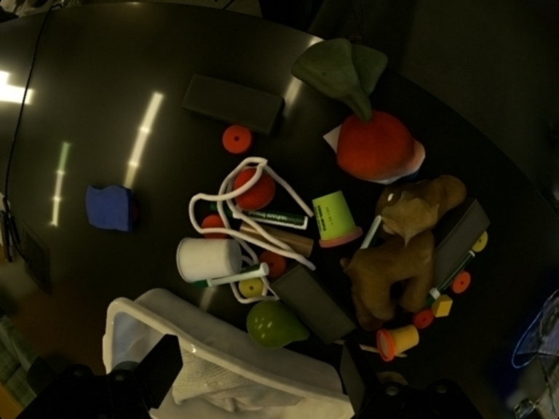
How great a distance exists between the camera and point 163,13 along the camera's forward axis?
0.862 feet

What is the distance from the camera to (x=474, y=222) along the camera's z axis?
25.2 cm

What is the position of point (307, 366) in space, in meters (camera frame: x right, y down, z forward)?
(0.040, 0.223, 0.288)

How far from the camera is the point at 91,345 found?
0.395 meters

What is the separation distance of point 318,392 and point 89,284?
0.451m

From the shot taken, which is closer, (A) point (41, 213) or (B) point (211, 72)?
(B) point (211, 72)

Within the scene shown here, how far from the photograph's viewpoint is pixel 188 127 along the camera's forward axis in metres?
0.292

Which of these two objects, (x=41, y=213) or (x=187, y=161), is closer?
(x=187, y=161)

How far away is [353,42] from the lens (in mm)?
545

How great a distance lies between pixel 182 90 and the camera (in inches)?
11.16

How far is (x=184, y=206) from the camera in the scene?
0.310m

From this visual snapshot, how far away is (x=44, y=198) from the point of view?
1.111 feet

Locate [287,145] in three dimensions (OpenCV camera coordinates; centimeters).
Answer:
(1.0, -7.8, 28.5)

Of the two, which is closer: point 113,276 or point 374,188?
point 374,188

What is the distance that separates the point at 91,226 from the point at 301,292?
37.1 centimetres

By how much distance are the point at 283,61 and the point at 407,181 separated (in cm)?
22.2

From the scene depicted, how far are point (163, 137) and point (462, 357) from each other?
2.174 ft
